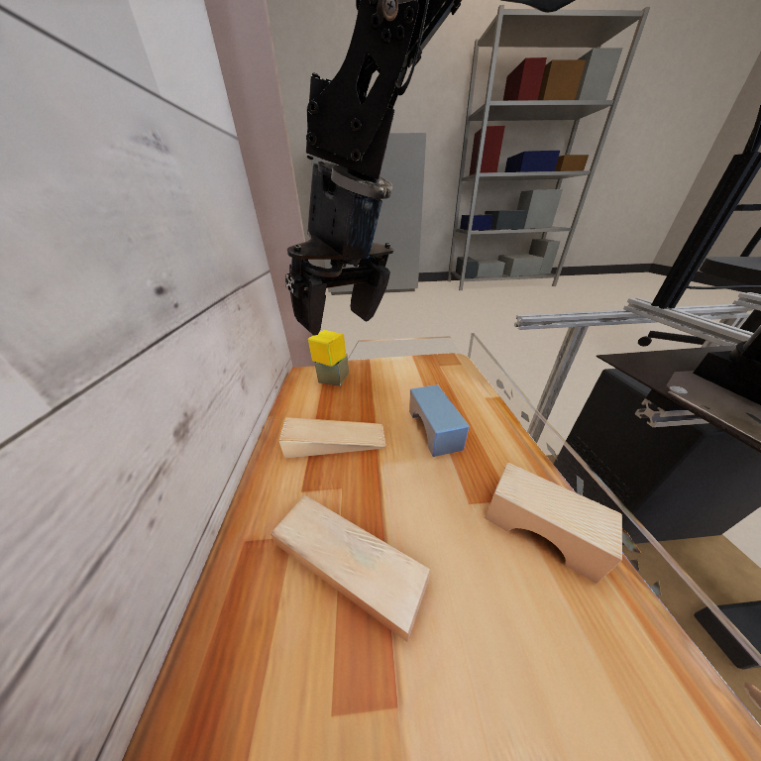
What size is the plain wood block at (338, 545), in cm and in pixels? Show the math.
True size: about 8.9 cm
Endpoints: (290, 510), (419, 606)
Size in pixels = sqrt((419 - 290)^2 + (606 - 510)^2) = 161 px
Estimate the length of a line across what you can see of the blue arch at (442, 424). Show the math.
True size: about 6.5 cm
Endpoints: (423, 387), (456, 451)
Size in pixels = sqrt((456 - 423)^2 + (451 - 387)^2) = 72 px
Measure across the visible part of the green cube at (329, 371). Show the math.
True size: about 3.8 cm
Endpoints: (317, 374), (348, 368)
Size in pixels = sqrt((348 - 317)^2 + (374 - 368)^2) = 32 px
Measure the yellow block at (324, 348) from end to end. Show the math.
True size: about 3.8 cm
Endpoints: (310, 350), (344, 346)
Size in pixels = sqrt((344 - 310)^2 + (350 - 346)^2) = 34 px
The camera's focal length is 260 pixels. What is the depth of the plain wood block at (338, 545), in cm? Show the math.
Distance from the camera = focal length * true size / size in pixels = 260 * 8.9 / 161 = 14.4 cm
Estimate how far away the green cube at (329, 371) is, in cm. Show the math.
Distance from the camera = focal length * true size / size in pixels = 260 * 3.8 / 32 = 30.9 cm
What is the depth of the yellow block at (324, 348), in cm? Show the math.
Distance from the camera = focal length * true size / size in pixels = 260 * 3.8 / 34 = 29.1 cm
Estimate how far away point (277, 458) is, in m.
0.220
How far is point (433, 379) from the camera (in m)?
0.316
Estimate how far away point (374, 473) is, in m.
0.205
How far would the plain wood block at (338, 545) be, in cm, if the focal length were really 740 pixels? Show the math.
Distance from the camera = focal length * true size / size in pixels = 740 * 8.9 / 161 = 40.9 cm
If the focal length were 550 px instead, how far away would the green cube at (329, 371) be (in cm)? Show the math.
Distance from the camera = focal length * true size / size in pixels = 550 * 3.8 / 32 = 65.3 cm
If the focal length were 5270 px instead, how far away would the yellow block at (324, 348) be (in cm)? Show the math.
Distance from the camera = focal length * true size / size in pixels = 5270 * 3.8 / 34 = 589.0 cm
